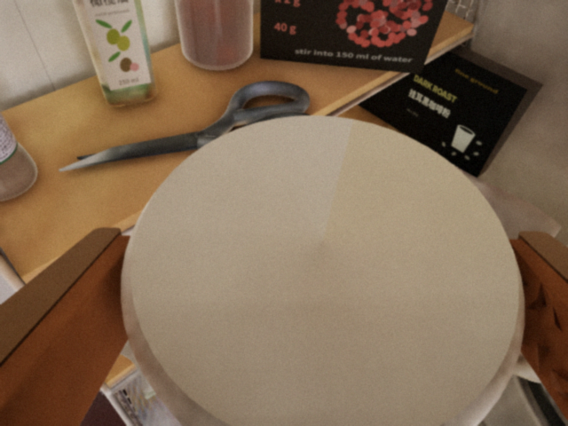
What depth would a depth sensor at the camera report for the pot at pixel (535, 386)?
~35.3 cm
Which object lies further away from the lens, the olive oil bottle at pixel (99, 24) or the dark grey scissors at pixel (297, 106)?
the dark grey scissors
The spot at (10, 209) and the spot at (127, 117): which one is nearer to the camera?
the spot at (10, 209)
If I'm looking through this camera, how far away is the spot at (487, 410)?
~4.5 cm
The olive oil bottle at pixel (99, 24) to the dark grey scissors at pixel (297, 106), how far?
~15.0 cm
